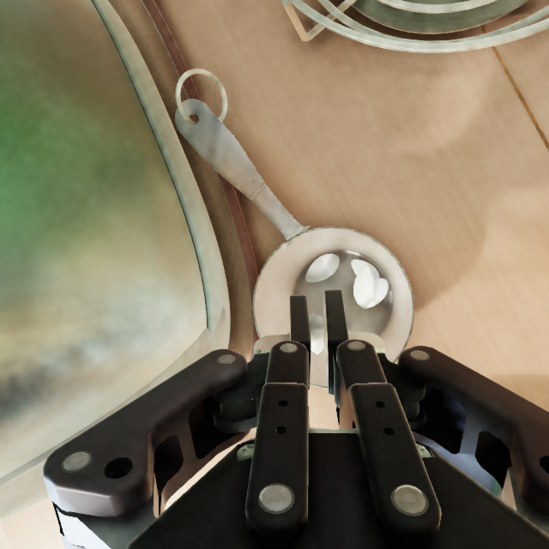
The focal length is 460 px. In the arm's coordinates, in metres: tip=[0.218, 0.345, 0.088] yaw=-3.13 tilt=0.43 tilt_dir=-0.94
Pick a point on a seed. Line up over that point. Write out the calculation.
Seed: pixel (366, 276)
Spot straight below the gripper: (334, 304)
Offset right in the picture ≈ 0.017 m
Offset up in the picture ≈ 0.015 m
Picture right, in the arm's axes = (cos(yaw), sin(yaw)) = (cos(-3.13), sin(-3.13)) = (-1.000, -0.012)
Picture up, in the arm's axes = (-sin(yaw), cos(yaw)) = (0.012, -1.000)
Move = offset right × picture right + offset up × picture up = 0.017 × (-1.000, -0.012) + 0.015 × (0.012, -1.000) = (-0.017, -0.015) m
New position = tip + move = (0.218, 0.345) + (-0.017, -0.015) = (0.201, 0.330) m
Distance to move = √((-0.017)² + (-0.015)²) = 0.023 m
Lined up before the move (within 0.02 m)? 0.023 ≥ 0.02, so no
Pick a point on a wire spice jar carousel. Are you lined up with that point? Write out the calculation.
Wire spice jar carousel: pixel (449, 20)
Spot straight below the gripper: (334, 304)
Offset right in the picture ≈ 0.053 m
Offset up in the picture ≈ 0.129 m
Picture right, in the arm's axes = (cos(yaw), sin(yaw)) = (cos(-3.13), sin(-3.13)) = (-1.000, -0.012)
Picture up, in the arm's axes = (-sin(yaw), cos(yaw)) = (0.012, -1.000)
Move = offset right × picture right + offset up × picture up = 0.053 × (-1.000, -0.012) + 0.129 × (0.012, -1.000) = (-0.051, -0.130) m
New position = tip + move = (0.218, 0.345) + (-0.051, -0.130) = (0.167, 0.215) m
Distance to move = √((-0.051)² + (-0.130)²) = 0.140 m
Lined up (within 0.02 m)? 0.140 ≥ 0.02, so no
